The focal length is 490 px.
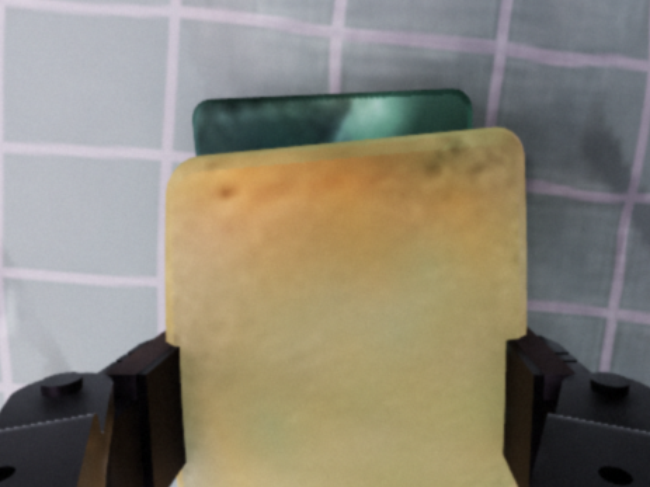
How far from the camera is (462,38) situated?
137mm

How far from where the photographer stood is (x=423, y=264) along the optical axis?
8.7 cm

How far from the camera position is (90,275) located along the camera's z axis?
0.515 ft

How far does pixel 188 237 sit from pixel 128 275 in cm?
7.6

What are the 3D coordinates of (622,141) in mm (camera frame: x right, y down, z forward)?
(90, -31, 138)

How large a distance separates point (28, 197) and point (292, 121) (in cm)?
8.9

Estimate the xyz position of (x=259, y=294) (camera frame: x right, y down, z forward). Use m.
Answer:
(-0.011, 0.009, 0.088)

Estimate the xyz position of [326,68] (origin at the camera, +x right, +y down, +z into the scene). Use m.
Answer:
(0.002, -0.050, 0.142)

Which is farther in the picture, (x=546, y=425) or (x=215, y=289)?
(x=215, y=289)

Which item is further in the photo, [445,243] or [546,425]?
[445,243]

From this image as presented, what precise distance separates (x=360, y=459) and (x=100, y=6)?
13.8 cm

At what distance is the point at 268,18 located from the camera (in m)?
0.14

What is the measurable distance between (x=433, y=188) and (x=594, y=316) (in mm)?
95

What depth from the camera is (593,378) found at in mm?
63

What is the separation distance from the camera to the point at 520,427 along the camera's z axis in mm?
78

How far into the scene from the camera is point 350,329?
0.287 ft

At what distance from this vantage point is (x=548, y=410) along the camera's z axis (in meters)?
0.07

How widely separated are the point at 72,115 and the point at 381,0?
9.4cm

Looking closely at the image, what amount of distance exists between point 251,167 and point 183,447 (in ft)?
0.17

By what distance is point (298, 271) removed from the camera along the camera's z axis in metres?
0.09
